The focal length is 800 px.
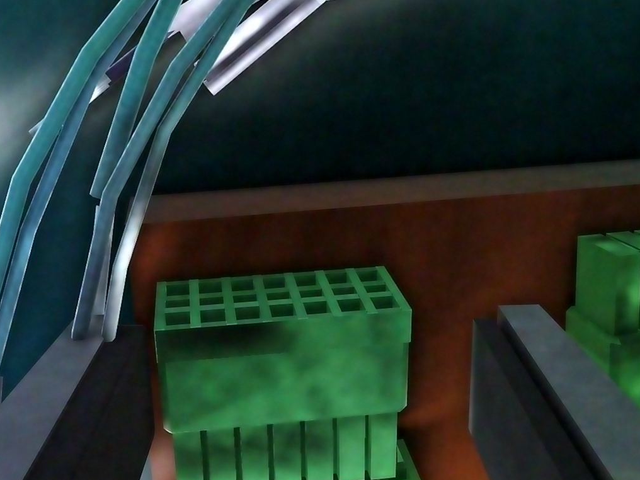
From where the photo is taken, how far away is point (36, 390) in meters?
0.064

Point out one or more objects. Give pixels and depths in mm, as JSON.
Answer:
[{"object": "green plug", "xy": [248, 395], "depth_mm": 81}]

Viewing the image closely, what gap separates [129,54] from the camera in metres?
0.090

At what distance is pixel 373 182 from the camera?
10.3cm

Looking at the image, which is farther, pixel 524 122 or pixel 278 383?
pixel 524 122

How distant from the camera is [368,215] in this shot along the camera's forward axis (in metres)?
0.091

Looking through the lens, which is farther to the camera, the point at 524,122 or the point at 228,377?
the point at 524,122

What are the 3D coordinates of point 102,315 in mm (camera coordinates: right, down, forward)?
(-22, 8, 79)

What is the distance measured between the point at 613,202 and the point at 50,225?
6.9cm

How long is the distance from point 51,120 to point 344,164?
0.142ft

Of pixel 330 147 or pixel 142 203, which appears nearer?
pixel 142 203

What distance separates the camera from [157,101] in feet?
0.237

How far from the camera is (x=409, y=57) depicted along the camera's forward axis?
10.2 centimetres

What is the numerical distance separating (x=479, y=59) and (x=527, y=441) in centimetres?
5.8

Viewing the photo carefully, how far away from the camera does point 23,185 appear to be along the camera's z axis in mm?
71

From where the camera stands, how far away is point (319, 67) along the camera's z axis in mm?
100

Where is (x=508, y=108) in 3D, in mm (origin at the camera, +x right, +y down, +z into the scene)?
(25, -17, 106)

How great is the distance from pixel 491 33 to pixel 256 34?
3.0 cm
